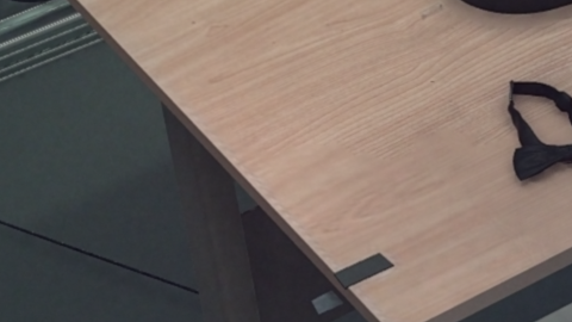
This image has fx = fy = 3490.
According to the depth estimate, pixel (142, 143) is 3.9 metres from the camera.
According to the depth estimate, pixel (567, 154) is 2.8 metres from the camera.
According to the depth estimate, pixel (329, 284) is 3.3 metres from the camera.
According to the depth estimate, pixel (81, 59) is 4.0 metres from the camera.
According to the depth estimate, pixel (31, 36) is 4.0 metres from the camera.
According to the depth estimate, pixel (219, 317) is 3.2 metres from the camera.
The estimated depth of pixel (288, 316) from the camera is 3.3 metres.
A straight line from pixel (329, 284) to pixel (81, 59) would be 0.8 metres long.
